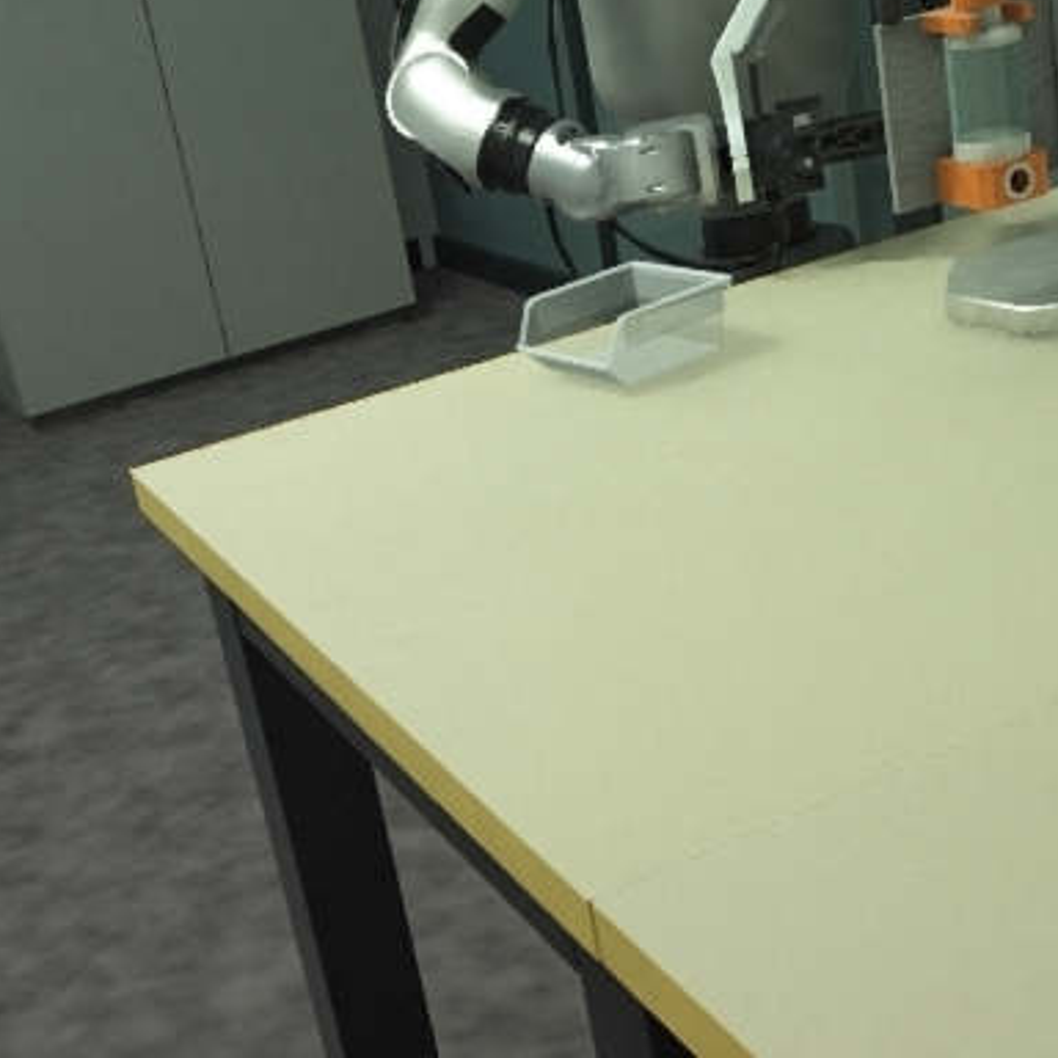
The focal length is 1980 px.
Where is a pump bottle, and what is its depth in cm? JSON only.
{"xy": [993, 92], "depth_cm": 105.8}
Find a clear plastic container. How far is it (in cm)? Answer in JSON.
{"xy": [632, 326], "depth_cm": 113.3}
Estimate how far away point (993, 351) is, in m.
1.099
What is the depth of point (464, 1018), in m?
1.945
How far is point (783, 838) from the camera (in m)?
0.663
